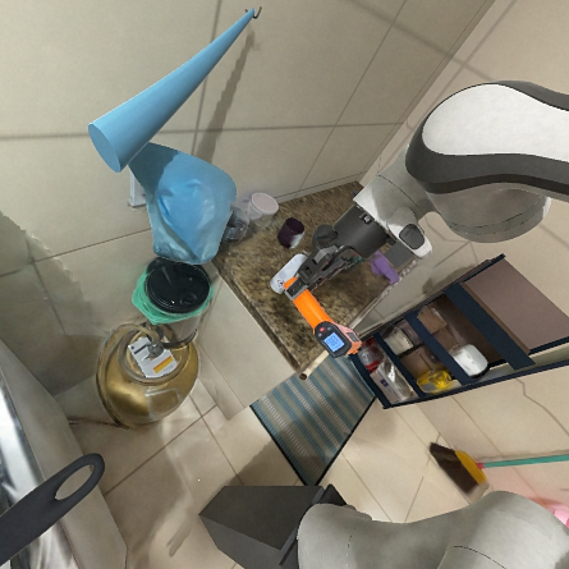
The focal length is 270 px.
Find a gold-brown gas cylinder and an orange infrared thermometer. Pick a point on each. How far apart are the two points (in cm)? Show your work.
Gold-brown gas cylinder: at (154, 376), depth ~ 97.6 cm
Orange infrared thermometer: at (340, 338), depth ~ 40.6 cm
Difference in the image plane ~ 58.9 cm
Depth difference = 97.6 - 40.6 = 57.0 cm
Distance = sqrt(difference in the image plane**2 + depth difference**2) = sqrt(58.9**2 + 57.0**2) = 82.0 cm
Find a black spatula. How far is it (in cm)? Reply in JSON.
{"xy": [12, 541], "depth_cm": 21.3}
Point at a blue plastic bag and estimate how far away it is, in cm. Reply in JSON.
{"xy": [203, 210], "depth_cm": 55.1}
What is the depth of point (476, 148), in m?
0.210
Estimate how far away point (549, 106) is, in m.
0.190
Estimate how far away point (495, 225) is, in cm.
27.4
